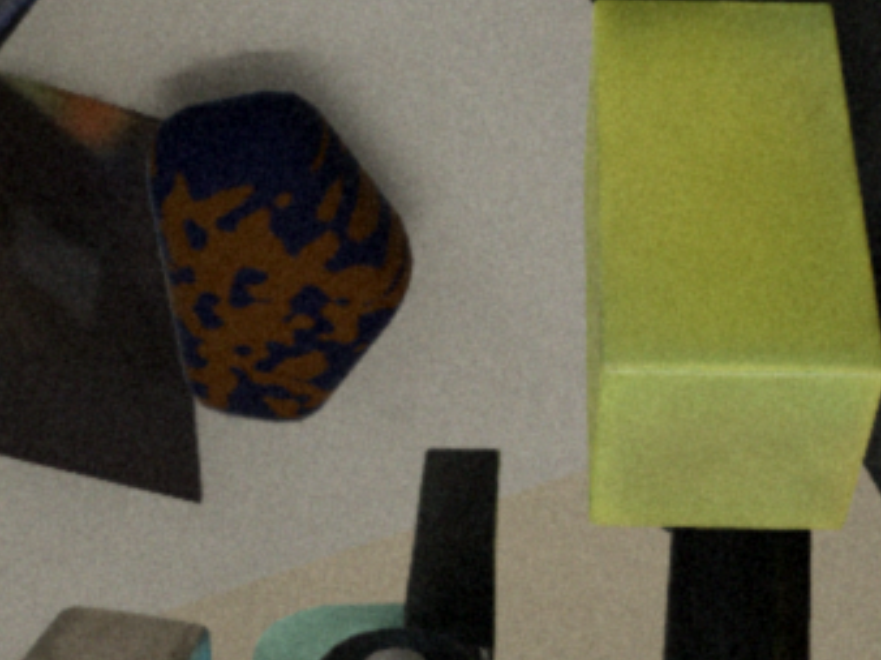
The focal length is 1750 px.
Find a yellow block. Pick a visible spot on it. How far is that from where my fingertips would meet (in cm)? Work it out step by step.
Where the fingertips would meet: at (801, 506), depth ≈ 17.4 cm
Yellow block: at (754, 337), depth ≈ 18.2 cm
Forward = object depth - fingertip depth = 18.2 - 17.4 = 0.8 cm
Right of the fingertips ≈ -0.4 cm
Down from the fingertips ≈ -1.7 cm
Total distance = sqrt(forward^2 + right^2 + down^2) = sqrt(0.8^2 + (-0.4)^2 + (-1.7)^2) = 1.9 cm
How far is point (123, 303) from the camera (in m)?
1.304
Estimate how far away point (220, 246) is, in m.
1.107
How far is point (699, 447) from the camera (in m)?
0.190
